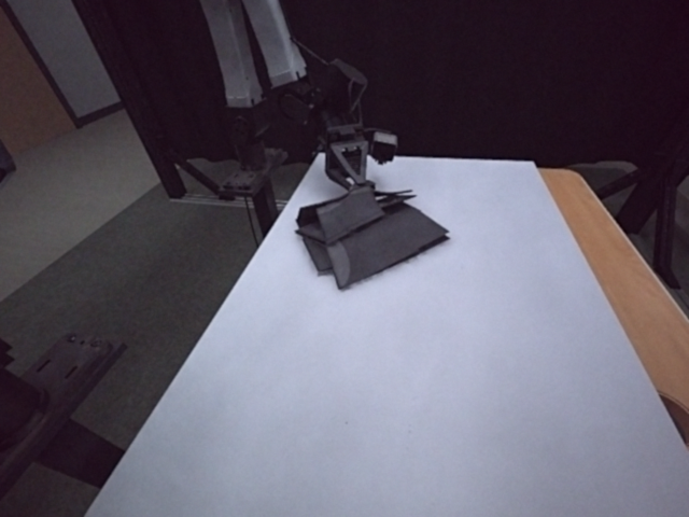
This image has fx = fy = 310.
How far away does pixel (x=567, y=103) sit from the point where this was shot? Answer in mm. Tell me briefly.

Roughly 1267 mm from the viewpoint.

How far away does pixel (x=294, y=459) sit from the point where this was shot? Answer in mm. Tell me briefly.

Roughly 281 mm from the viewpoint.

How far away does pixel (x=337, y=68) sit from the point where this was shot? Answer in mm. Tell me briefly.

Roughly 523 mm from the viewpoint.

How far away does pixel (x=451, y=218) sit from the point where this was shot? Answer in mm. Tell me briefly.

Roughly 548 mm from the viewpoint.

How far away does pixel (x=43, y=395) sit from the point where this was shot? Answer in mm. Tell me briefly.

Roughly 317 mm from the viewpoint.

